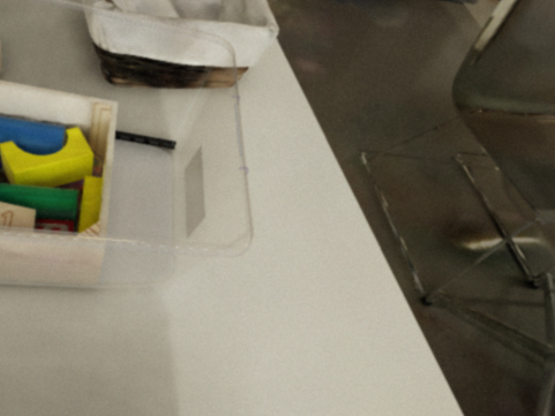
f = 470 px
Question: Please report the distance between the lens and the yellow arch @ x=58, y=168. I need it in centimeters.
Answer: Roughly 35.8cm

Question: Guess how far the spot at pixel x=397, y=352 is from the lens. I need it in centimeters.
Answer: Roughly 42.8cm

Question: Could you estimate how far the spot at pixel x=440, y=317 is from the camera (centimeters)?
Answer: Roughly 145.1cm

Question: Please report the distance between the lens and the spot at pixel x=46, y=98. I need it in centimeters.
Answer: Roughly 35.8cm

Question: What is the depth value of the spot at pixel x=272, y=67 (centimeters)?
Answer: Roughly 59.2cm

